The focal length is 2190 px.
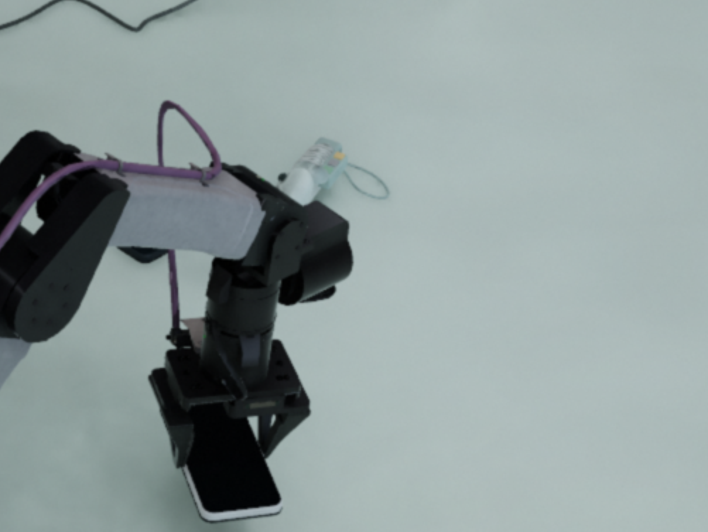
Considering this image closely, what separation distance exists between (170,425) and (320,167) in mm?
523

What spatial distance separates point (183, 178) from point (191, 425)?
25.9 centimetres

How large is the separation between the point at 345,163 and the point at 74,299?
806 millimetres

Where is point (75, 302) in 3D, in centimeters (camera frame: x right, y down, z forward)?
(-19.6, 2.5, 154.0)

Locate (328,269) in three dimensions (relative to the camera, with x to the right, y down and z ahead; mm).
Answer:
(-21, 3, 1799)

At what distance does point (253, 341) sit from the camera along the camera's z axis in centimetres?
176.8

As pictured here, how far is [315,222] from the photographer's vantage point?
5.870 ft

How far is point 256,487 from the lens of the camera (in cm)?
184.2

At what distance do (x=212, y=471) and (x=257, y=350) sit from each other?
5.48 inches

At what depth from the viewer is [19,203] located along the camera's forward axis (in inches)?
61.72

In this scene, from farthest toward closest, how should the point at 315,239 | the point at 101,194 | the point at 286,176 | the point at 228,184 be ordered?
the point at 286,176
the point at 315,239
the point at 228,184
the point at 101,194

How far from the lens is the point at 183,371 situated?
5.929 feet

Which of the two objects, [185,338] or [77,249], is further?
[185,338]

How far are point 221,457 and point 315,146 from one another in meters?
0.548

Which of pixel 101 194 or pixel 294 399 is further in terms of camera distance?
pixel 294 399

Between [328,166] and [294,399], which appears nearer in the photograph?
[294,399]

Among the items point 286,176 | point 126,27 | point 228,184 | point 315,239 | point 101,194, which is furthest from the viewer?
point 126,27

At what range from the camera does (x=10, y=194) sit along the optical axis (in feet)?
5.024

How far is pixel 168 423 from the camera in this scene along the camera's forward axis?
70.54 inches

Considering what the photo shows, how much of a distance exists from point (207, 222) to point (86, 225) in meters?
0.155

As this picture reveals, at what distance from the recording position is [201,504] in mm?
1818

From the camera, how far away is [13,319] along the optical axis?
1.501 meters

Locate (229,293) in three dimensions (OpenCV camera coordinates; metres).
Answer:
(-0.099, 0.022, 1.743)
